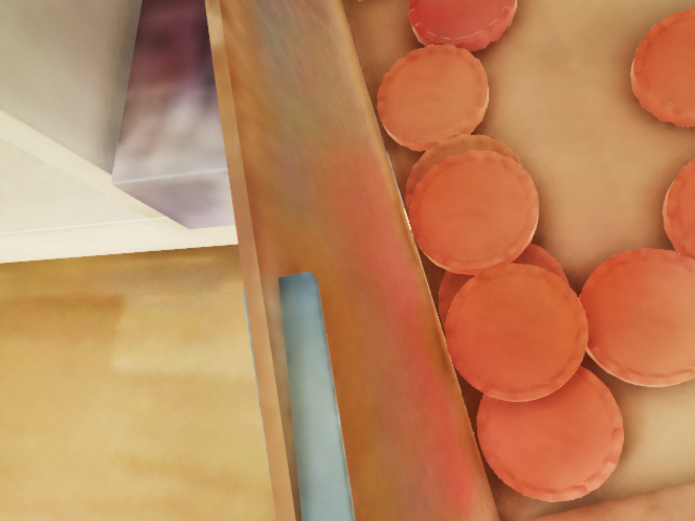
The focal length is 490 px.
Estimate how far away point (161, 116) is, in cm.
17.3
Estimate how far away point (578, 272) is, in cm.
12.4
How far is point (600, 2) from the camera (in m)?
0.140
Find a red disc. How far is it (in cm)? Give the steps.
Position in the image: (525, 326)
Edges: (464, 284), (568, 379)
Apparent span = sqrt((568 - 464)^2 + (379 - 284)^2) = 141 px
Actual span ≈ 3.2 cm
Distance = focal length * actual span / apparent span = 490 * 3.2 / 141 = 11.1 cm
